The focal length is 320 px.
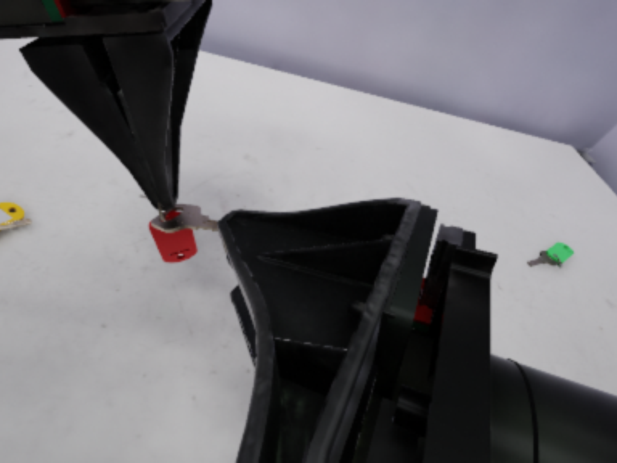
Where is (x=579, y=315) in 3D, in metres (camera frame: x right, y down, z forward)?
(0.290, 0.091, 0.362)

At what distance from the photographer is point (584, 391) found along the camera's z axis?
79 mm

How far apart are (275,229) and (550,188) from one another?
0.568m

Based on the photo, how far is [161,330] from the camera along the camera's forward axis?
0.775 ft

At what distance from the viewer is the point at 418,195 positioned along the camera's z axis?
1.412 ft

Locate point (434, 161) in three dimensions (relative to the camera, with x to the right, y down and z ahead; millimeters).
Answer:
(189, -106, 497)

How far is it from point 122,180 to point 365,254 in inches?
12.04

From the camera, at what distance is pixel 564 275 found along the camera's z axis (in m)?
0.400

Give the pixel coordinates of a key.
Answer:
(180, 227)

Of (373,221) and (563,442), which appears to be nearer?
(563,442)

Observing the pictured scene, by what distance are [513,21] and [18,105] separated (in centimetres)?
70.2

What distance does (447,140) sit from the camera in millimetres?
553

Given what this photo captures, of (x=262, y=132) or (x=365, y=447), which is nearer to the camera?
(x=365, y=447)

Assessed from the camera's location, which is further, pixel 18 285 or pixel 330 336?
pixel 18 285

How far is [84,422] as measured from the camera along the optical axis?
0.624 ft

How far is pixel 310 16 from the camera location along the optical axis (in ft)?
1.719

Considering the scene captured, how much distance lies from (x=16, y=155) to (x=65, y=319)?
7.66 inches

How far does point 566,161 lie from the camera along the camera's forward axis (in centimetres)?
61.7
